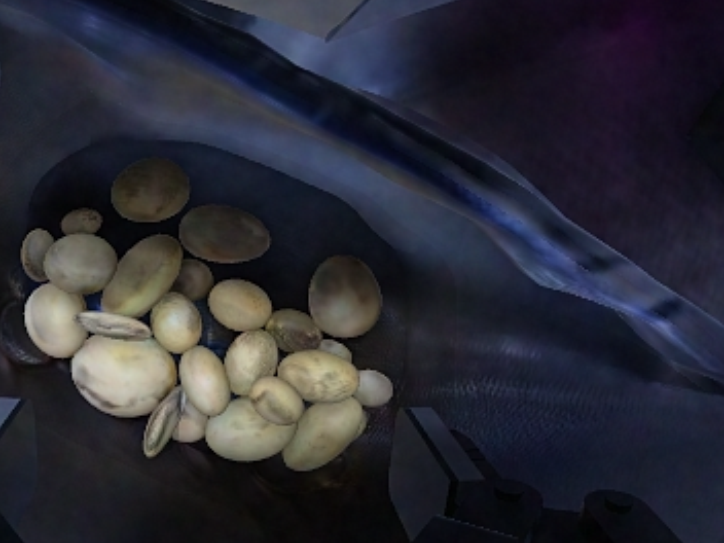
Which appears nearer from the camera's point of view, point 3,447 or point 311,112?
point 3,447

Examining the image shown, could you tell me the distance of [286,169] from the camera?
1.314 ft

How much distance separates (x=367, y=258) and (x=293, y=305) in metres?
0.06

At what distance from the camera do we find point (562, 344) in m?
0.34

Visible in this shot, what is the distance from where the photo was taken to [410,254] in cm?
42.2

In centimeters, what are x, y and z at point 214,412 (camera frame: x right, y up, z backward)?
(-9.1, -8.8, -42.4)

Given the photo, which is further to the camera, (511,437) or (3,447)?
(511,437)

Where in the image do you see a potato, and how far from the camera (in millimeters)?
[186, 332], 424 millimeters

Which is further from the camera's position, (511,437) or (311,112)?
(511,437)

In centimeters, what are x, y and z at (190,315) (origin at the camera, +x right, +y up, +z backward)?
(-10.7, -2.7, -42.6)

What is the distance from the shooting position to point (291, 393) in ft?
1.36

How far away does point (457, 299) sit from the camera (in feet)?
1.31

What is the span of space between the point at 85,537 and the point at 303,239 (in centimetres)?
21.8

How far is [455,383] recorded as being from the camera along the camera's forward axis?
16.13 inches

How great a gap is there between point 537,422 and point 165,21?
0.26 metres

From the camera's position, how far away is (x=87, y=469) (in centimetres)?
37.4

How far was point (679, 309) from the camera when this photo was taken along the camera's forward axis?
0.727ft

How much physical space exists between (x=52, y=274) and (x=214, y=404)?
12.9 cm
